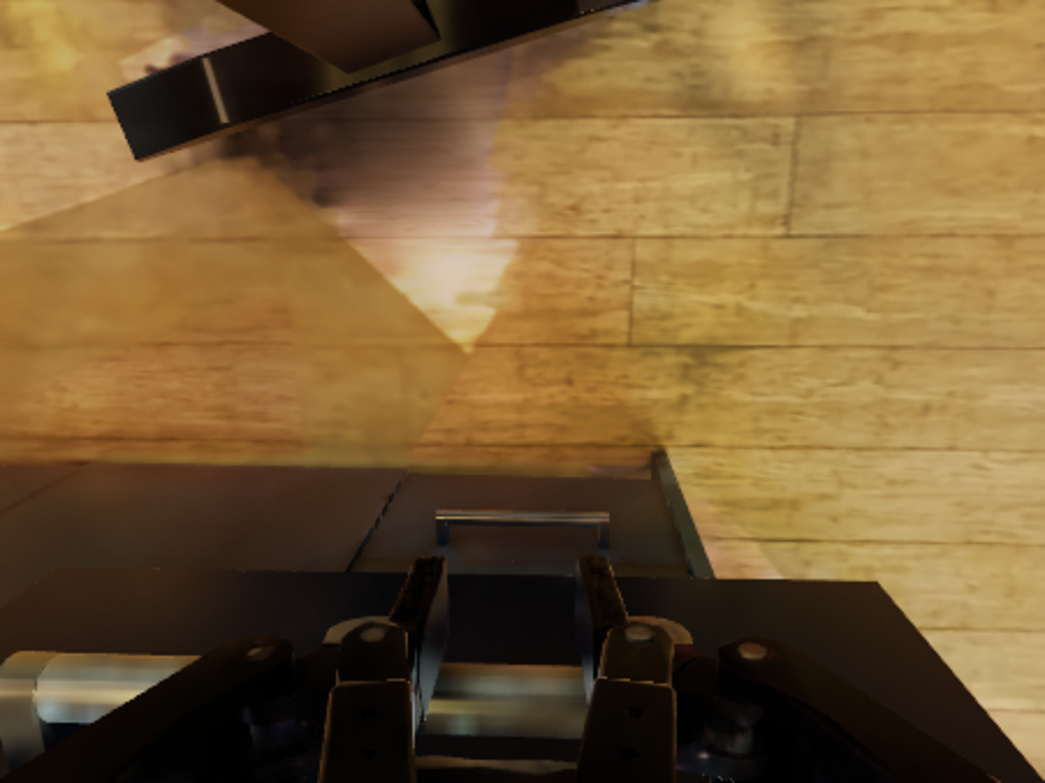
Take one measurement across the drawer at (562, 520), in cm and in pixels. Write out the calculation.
Real size: about 31.5 cm
Opposite edges: (384, 513), (676, 526)
Size in the image = sqrt((676 - 384)^2 + (526 - 513)^2) = 292 px
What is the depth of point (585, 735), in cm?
9.6
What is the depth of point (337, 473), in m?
0.925
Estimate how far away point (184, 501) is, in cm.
83.9
